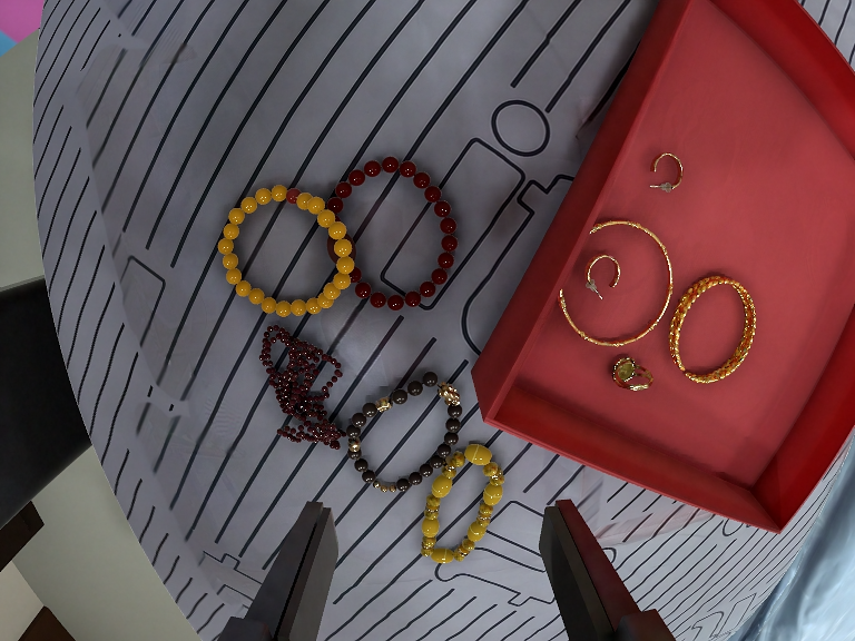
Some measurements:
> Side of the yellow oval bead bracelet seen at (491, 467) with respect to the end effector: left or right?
Right, no doubt.
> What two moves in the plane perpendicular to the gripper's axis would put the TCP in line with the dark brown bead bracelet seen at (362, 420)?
To line the gripper up with the dark brown bead bracelet seen at (362, 420) in its own frame, it should move 1.4 inches left and 0.6 inches down.
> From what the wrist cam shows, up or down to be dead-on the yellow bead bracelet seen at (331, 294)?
It's up.
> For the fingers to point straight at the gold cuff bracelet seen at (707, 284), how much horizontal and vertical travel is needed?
Slide 5.4 inches right and 2.1 inches up.
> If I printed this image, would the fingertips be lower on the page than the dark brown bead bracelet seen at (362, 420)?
Yes.
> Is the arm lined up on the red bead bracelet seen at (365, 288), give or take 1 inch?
No
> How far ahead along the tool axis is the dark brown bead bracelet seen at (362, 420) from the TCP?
About 4.0 inches.
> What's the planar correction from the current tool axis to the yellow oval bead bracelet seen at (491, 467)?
The gripper should go 1.2 inches right and 1.7 inches down.
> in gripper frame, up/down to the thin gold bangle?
Jog 1.3 inches up.
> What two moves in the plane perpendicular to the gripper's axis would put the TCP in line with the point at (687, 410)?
The in-plane displacement from the gripper axis to the point at (687, 410) amounts to 5.8 inches right and 0.8 inches down.
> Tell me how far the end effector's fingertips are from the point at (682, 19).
Approximately 7.6 inches.
